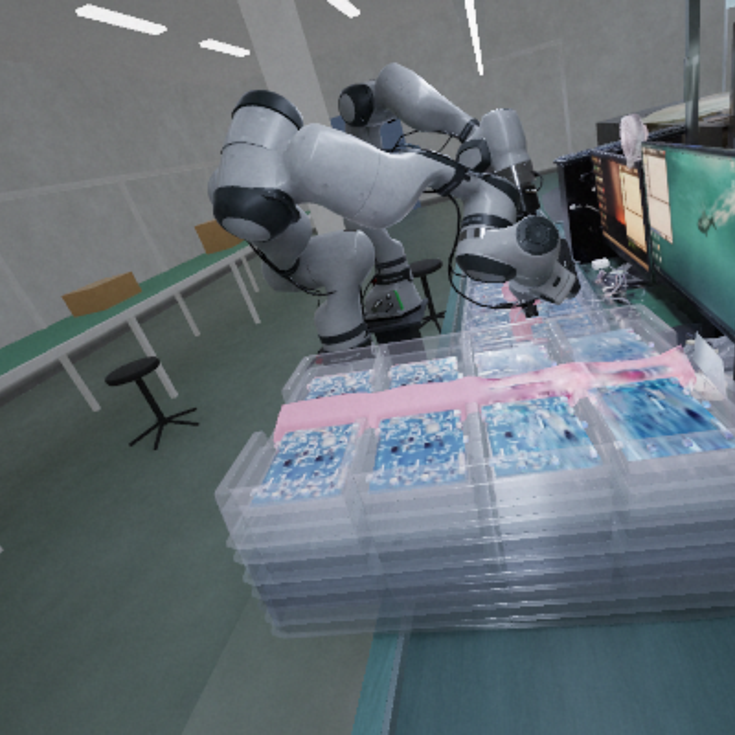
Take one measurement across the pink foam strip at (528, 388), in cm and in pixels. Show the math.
Physical size ~ 55.2 cm
Opposite edges: (277, 421), (692, 367)
Apparent size = sqrt((692 - 277)**2 + (421 - 367)**2) = 418 px
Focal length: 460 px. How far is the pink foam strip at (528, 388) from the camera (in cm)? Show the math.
Distance = focal length * physical size / apparent size = 460 * 55.2 / 418 = 60.7 cm
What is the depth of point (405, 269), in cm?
157.8
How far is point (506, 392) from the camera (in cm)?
60.6
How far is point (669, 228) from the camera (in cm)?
101.3
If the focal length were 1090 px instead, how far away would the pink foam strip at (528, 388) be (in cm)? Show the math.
Distance = focal length * physical size / apparent size = 1090 * 55.2 / 418 = 143.9 cm
